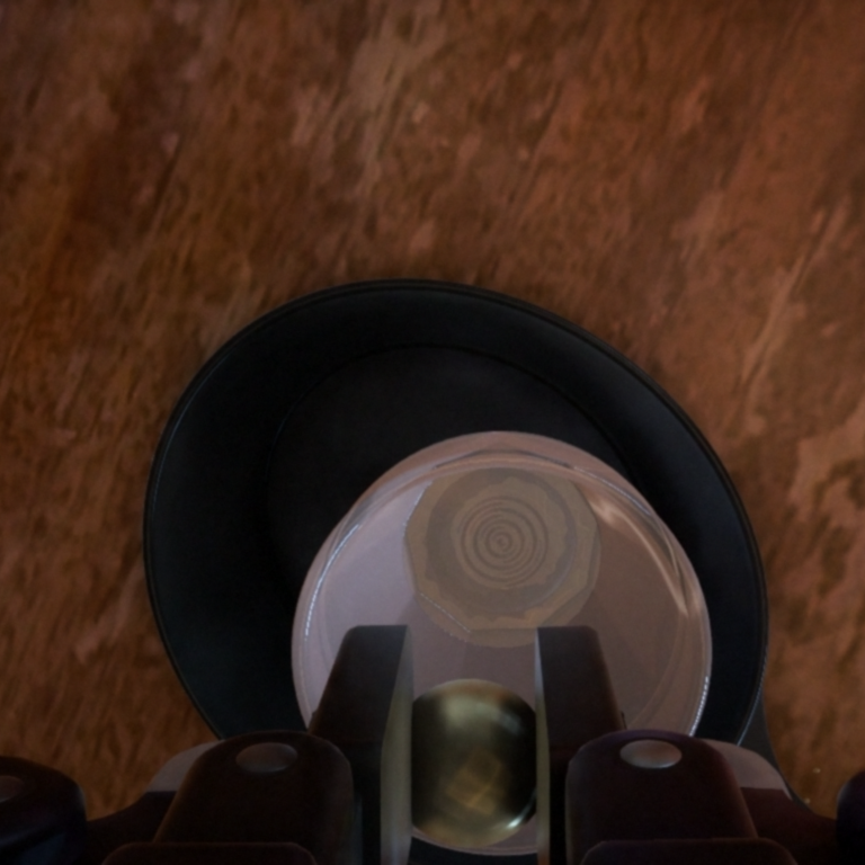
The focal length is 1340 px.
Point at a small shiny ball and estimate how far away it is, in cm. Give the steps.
Position in the image: (449, 766)
Edges: (474, 679), (474, 846)
Apparent span = 846 − 679 = 167 px
True span ≈ 1.7 cm
Distance from the camera = focal length × true span ÷ apparent span = 1340 × 1.7 ÷ 167 = 13.6 cm
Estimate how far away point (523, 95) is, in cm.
21.7
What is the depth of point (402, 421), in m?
0.223
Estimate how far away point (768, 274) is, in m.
0.221
